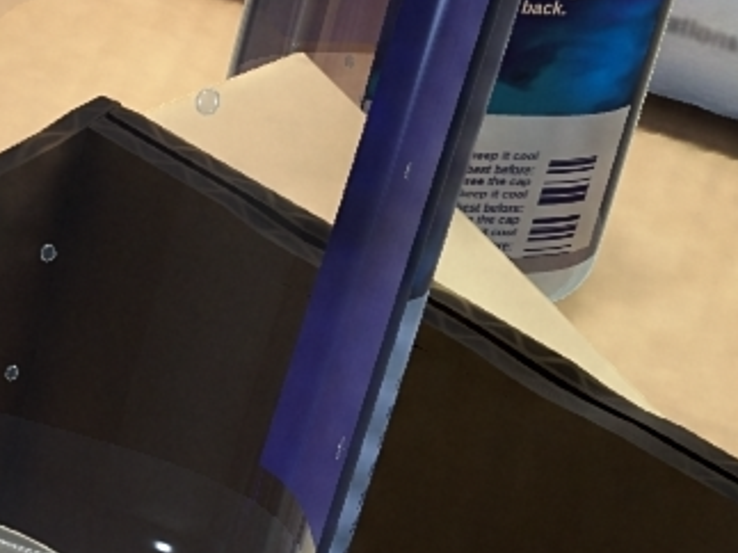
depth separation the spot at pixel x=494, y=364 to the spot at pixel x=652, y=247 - 47 centimetres.
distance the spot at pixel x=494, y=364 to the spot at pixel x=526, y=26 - 40 centimetres.
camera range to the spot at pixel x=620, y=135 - 114 centimetres.
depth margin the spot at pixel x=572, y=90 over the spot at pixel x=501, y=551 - 40 centimetres.
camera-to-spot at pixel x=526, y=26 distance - 111 centimetres.
